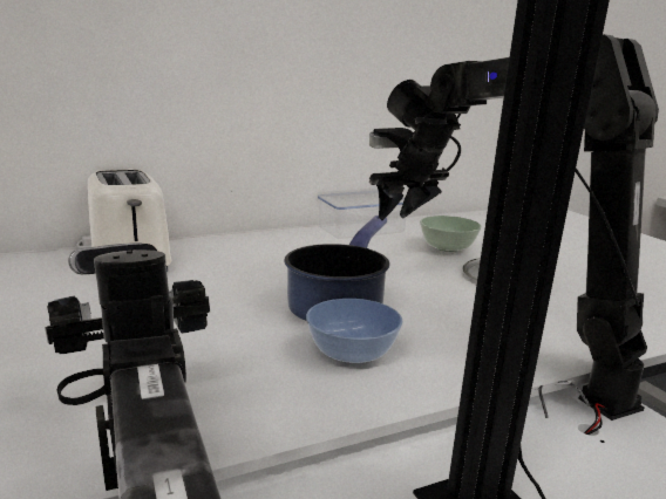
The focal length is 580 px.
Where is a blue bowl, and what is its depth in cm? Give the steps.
Pixel: (330, 326)
Opposite edges: (309, 330), (399, 330)
Apparent size = 399 - 309 = 90 px
True size: about 12.1 cm
Distance = focal length * true size / apparent size = 580 * 12.1 / 90 = 78.0 cm
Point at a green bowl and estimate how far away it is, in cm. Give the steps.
Pixel: (439, 232)
Opposite edges: (422, 233), (478, 233)
Apparent size = 478 - 422 = 56 px
True size: about 11.9 cm
Distance = focal length * true size / apparent size = 580 * 11.9 / 56 = 123.2 cm
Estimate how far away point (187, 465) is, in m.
0.332
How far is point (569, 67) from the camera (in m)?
0.422
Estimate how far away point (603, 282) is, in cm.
73.8
